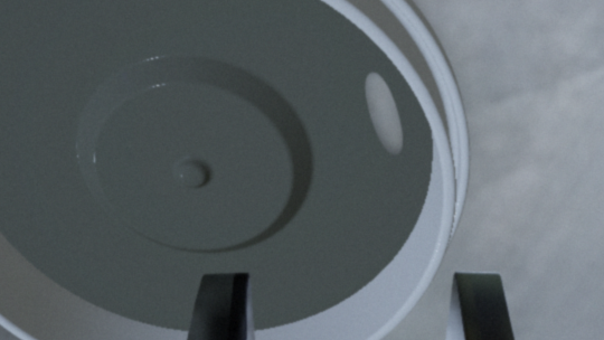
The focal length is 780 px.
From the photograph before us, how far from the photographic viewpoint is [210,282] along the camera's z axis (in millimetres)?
116

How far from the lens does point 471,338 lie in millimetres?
104

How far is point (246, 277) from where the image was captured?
11.7 centimetres

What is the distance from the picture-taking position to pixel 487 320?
107 mm

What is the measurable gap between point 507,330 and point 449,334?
0.017m

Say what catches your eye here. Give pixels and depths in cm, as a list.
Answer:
- round lid (159,28): 14.5 cm

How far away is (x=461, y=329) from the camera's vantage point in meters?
0.108

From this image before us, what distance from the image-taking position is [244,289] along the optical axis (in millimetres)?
115

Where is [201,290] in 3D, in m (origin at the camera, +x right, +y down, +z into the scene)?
(-0.015, 0.018, 0.115)

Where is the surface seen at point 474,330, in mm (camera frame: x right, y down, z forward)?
(24, 22, 105)

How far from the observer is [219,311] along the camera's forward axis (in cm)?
11.1

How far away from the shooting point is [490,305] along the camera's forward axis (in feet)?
0.359
